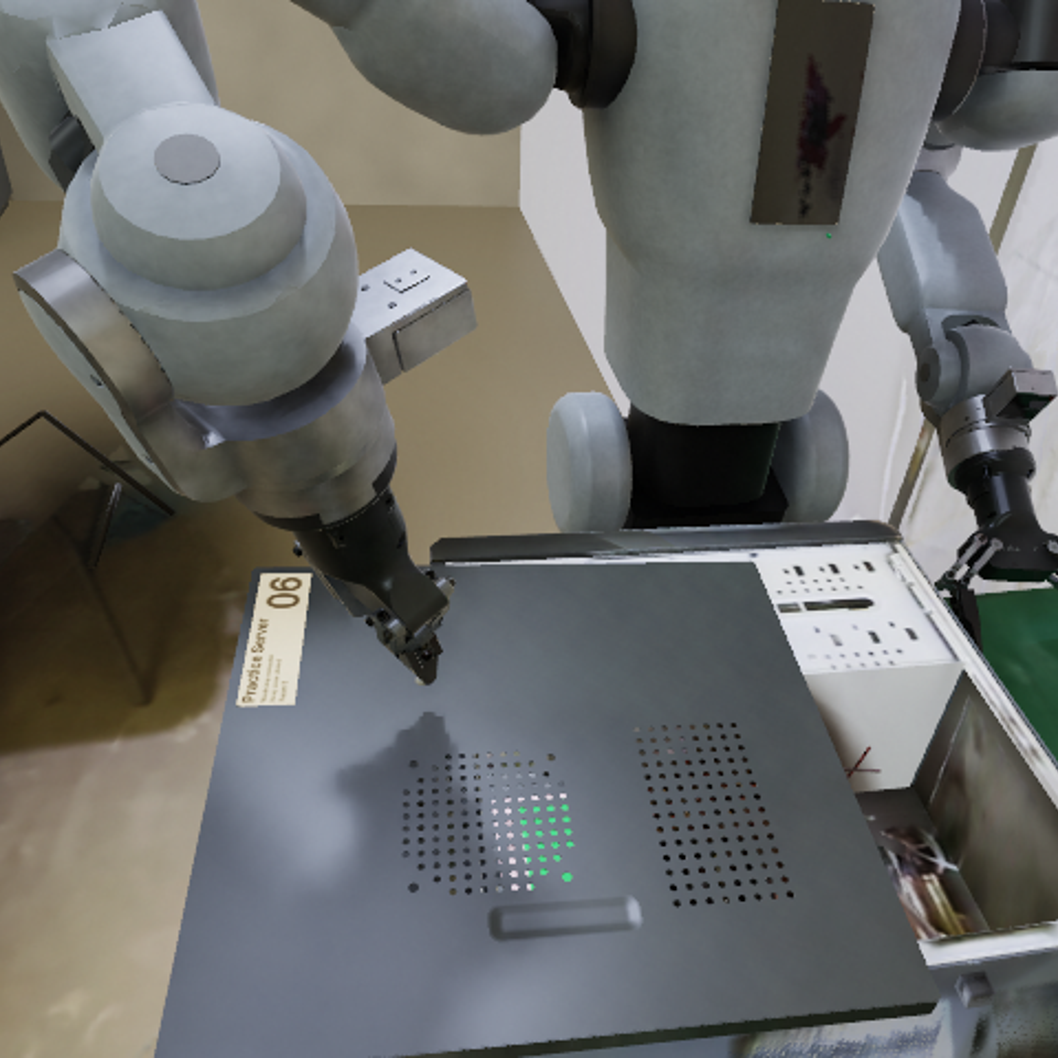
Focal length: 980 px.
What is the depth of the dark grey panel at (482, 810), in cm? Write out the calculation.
Actual span ≈ 36.2 cm
Edge pixels: (202, 814), (859, 805)
Apparent span = √((859 - 202)² + (814 - 805)²) = 657 px
Depth = focal length × actual span / apparent span = 980 × 36.2 / 657 = 54.0 cm
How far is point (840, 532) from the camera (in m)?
0.778
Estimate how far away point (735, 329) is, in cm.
77.2
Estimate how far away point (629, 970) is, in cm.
47.1
